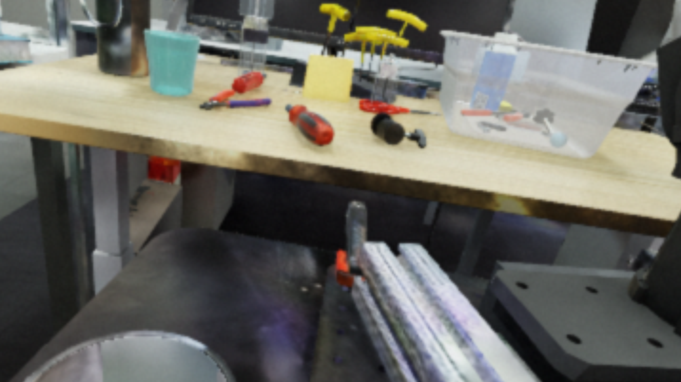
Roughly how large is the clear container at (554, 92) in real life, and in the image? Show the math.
Actual span ≈ 26.2 cm
Edges: (441, 82), (621, 111)
Span in the image = sqrt((621 - 441)^2 + (111 - 82)^2) = 182 px
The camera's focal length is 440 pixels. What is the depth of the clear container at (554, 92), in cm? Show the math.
Distance from the camera = focal length * actual span / span in the image = 440 * 26.2 / 182 = 63.3 cm
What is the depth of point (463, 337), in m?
0.223
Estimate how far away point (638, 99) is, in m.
0.989
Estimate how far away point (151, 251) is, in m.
0.359
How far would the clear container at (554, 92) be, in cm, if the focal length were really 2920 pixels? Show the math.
Distance from the camera = focal length * actual span / span in the image = 2920 * 26.2 / 182 = 420.4 cm
